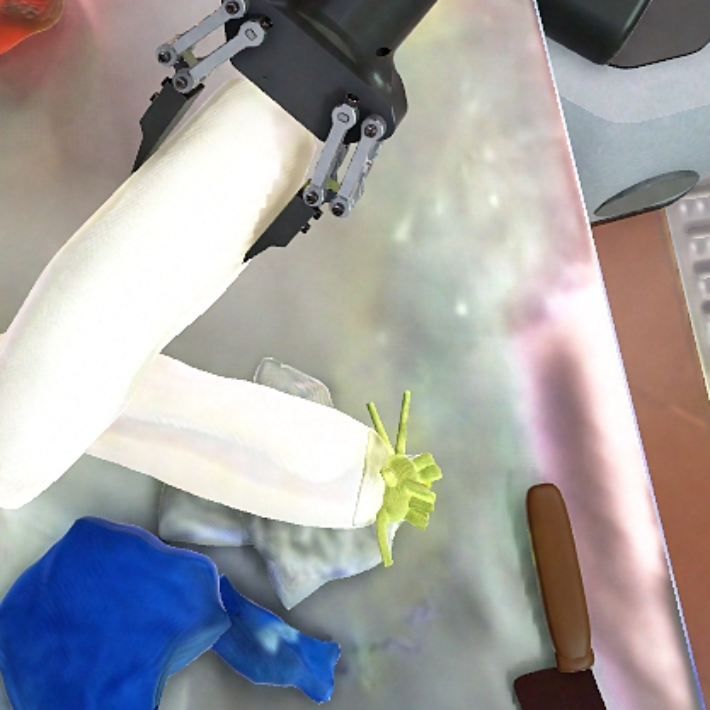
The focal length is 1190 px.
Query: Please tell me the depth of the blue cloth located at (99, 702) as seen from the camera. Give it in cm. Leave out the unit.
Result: 69.6
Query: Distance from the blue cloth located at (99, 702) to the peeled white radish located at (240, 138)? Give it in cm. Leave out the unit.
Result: 35.0
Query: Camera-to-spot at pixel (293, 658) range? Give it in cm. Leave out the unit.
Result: 70.3
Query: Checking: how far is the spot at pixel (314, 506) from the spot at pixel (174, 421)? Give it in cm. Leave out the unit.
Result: 9.1
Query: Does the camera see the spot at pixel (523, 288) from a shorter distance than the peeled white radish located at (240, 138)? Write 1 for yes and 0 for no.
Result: 0
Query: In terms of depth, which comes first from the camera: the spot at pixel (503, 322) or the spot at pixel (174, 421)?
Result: spot at pixel (174, 421)
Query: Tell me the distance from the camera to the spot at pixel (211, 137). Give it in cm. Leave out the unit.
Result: 54.5
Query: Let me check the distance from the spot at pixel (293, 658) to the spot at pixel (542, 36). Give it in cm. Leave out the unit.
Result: 44.3
